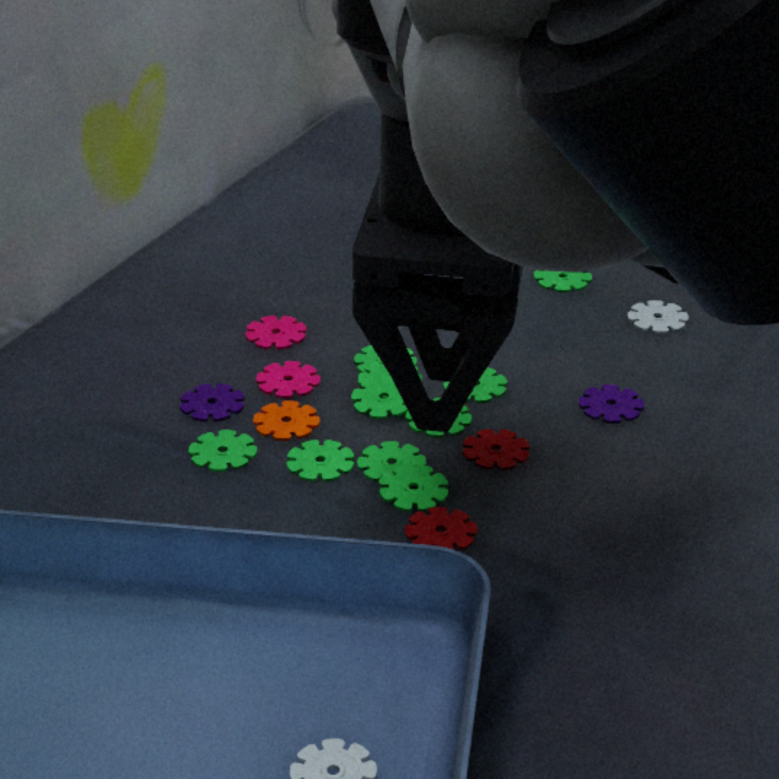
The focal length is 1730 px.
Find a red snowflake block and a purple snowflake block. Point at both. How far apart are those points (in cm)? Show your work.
Red snowflake block: pixel (438, 517), depth ≈ 78.0 cm
Purple snowflake block: pixel (196, 402), depth ≈ 85.8 cm
Difference across the image ≈ 12.9 cm
Depth difference = 85.8 - 78.0 = 7.8 cm
Total distance = √(difference across the image² + depth difference²) = √(12.9² + 7.8²) = 15.1 cm
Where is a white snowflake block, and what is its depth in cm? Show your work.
Position in the image: (640, 314)
Edges: (628, 316), (688, 316)
Apparent size = 688 - 628 = 60 px
Real size ≈ 3.3 cm
Depth = focal length · real size / apparent size = 1730 · 3.3 / 60 = 95.2 cm
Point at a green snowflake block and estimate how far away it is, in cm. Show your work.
Position in the image: (404, 493)
Edges: (381, 488), (444, 488)
Apparent size = 444 - 381 = 63 px
Real size ≈ 2.9 cm
Depth = focal length · real size / apparent size = 1730 · 2.9 / 63 = 79.6 cm
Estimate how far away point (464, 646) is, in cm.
70.3
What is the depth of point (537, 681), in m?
0.69
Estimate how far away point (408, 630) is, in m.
0.71
